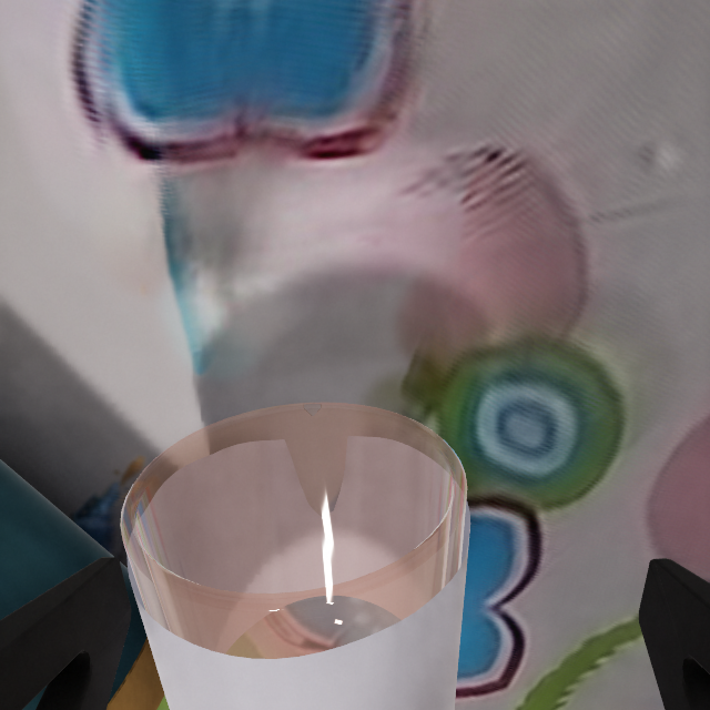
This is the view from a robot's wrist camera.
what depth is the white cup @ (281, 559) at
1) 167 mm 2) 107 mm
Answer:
1
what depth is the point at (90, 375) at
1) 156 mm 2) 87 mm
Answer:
1
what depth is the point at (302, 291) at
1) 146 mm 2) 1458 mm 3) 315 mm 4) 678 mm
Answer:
1
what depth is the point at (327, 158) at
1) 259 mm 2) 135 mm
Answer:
2
